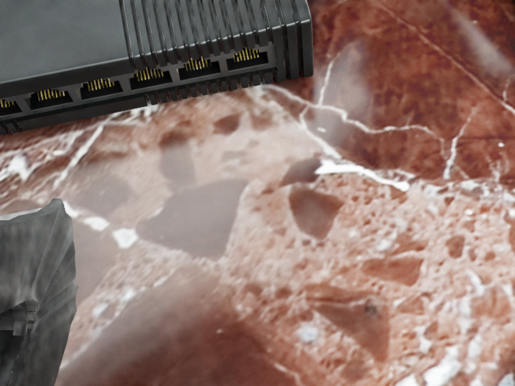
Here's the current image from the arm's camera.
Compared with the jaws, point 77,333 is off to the left.
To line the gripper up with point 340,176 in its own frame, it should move 4 mm right and 42 mm down.
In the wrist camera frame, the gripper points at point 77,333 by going down.
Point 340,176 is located 123 mm from the end effector's fingertips.
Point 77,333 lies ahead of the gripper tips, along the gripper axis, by 77 mm.
